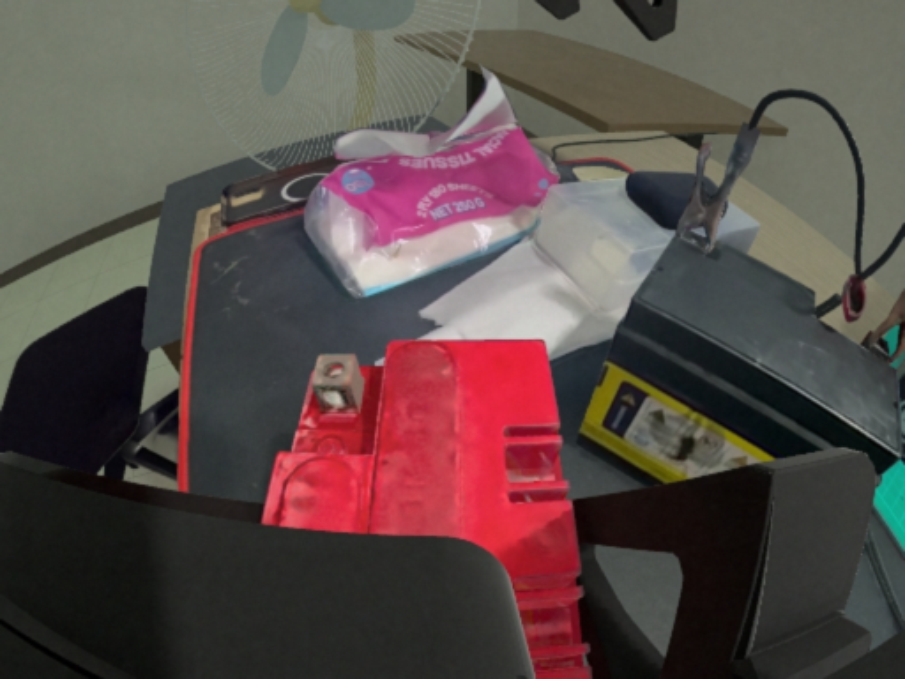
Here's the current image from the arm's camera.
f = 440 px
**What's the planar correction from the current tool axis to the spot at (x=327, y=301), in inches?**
2.7 in to the left, 3.0 in up.

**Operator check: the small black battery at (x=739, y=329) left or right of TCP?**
Right.

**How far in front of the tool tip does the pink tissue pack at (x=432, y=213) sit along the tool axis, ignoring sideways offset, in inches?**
6.5 in.

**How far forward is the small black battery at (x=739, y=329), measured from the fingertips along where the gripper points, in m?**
0.012 m.

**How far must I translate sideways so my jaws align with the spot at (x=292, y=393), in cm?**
7.3 cm to the left.

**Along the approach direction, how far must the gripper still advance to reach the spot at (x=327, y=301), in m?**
0.152 m.

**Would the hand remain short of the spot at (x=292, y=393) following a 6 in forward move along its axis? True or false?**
False.

